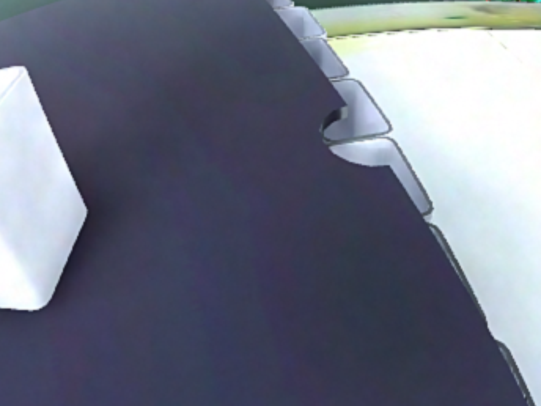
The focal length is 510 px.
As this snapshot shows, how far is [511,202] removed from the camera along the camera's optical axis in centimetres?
20.9

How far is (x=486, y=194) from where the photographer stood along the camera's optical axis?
213 millimetres

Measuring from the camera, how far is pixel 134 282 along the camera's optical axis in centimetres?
11.7

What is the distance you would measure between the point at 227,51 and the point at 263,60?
1.8cm

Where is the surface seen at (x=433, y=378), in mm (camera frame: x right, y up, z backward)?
(33, -34, -95)

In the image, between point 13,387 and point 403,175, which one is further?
point 403,175

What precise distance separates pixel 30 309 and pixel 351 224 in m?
0.083

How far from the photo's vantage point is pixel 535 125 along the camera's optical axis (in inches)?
9.83

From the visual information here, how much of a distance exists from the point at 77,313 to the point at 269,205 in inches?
2.19

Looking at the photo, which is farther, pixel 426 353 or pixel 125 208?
pixel 125 208

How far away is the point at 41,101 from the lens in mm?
185

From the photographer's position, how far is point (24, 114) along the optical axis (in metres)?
0.104

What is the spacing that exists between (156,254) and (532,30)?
34.2 centimetres

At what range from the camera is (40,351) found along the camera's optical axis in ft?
0.344

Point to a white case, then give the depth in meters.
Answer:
(13,244), 0.101 meters

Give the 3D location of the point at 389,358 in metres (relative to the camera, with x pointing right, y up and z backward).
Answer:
(0.025, -0.031, -0.099)

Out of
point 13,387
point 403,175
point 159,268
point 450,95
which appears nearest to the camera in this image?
point 13,387

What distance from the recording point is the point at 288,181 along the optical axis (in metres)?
0.138
